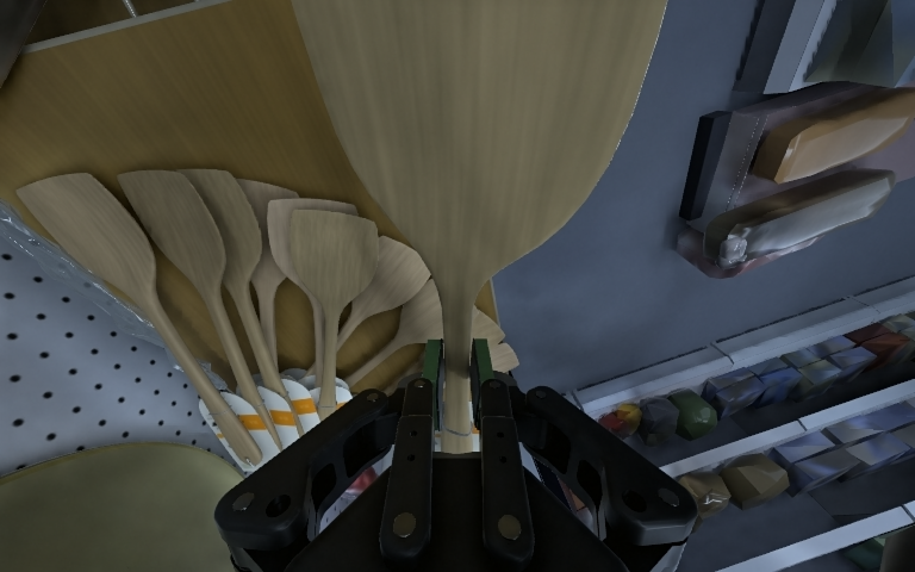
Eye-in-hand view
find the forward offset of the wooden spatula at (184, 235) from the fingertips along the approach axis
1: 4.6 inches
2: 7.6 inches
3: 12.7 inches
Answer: 1
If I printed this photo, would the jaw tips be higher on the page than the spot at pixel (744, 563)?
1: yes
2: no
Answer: 1
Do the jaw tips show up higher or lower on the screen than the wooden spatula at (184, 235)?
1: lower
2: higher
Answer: 1
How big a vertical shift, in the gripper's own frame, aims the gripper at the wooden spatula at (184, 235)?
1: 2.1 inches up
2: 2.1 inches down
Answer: 1
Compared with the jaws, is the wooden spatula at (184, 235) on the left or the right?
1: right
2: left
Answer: 2
